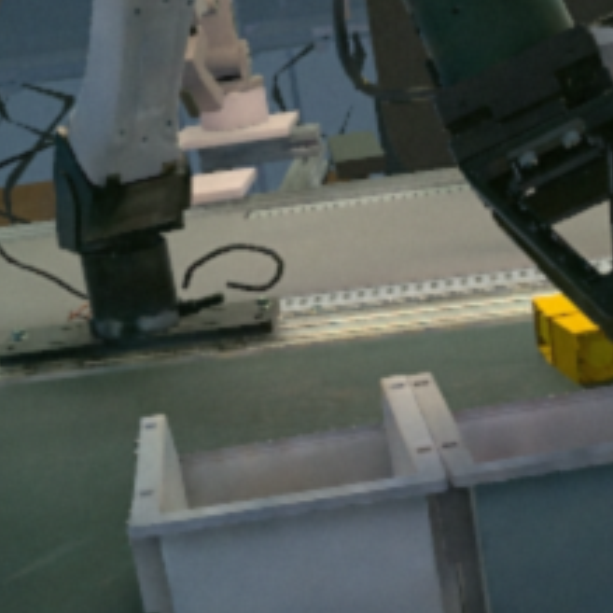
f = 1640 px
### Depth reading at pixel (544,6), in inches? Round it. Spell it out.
Twenty-six inches.

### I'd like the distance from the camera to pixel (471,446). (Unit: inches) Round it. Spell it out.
Thirty inches.

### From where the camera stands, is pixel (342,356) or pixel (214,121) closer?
Pixel (342,356).

